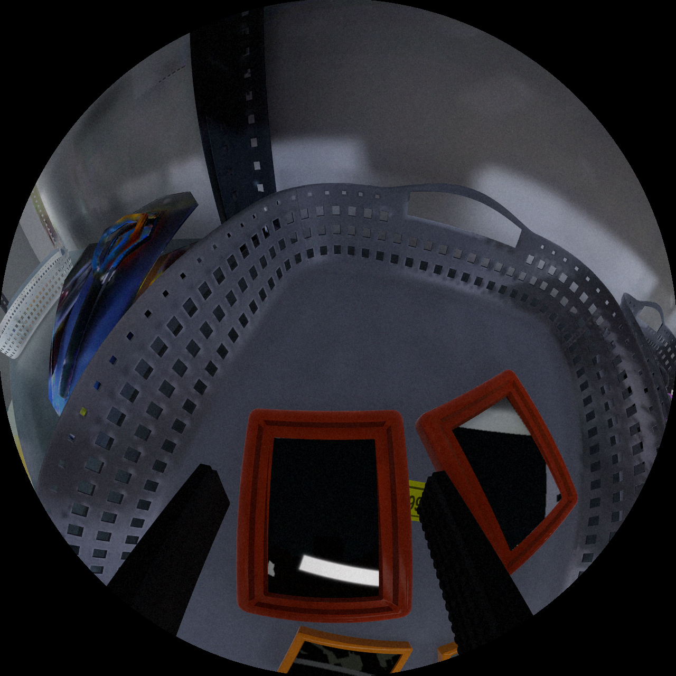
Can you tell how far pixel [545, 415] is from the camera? 0.107 m
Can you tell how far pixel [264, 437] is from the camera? 0.097 m
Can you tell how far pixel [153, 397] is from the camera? 0.079 m
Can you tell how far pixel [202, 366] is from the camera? 0.106 m
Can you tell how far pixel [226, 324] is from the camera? 0.120 m
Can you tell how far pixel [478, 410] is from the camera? 0.104 m
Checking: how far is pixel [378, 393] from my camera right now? 0.124 m
